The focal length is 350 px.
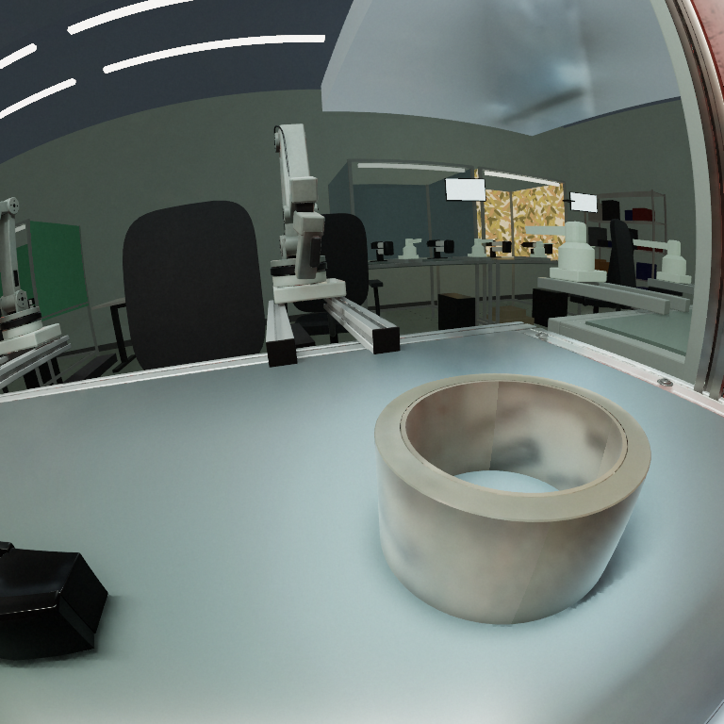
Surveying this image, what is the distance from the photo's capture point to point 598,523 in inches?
2.73

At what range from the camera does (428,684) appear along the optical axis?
0.069 metres

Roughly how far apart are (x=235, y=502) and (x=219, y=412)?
0.116m

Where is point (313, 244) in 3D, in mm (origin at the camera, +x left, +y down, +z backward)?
(57, -137, -395)

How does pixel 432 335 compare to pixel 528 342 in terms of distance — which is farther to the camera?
pixel 432 335

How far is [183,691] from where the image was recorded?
6.2cm

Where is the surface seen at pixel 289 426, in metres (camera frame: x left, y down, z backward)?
(0.048, 0.043, -0.230)

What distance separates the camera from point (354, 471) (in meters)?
0.178

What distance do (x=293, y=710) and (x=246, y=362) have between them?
1.192ft

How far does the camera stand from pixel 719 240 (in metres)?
0.174

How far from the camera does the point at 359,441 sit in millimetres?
207

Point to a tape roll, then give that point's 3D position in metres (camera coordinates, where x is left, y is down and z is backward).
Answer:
(487, 557), at (-0.033, 0.051, -0.078)

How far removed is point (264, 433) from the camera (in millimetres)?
223

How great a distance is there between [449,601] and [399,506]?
37mm

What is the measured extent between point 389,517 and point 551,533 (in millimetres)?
52

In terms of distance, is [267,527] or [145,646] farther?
[267,527]

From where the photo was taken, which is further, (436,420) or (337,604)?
(436,420)

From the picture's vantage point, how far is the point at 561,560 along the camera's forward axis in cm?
7.3
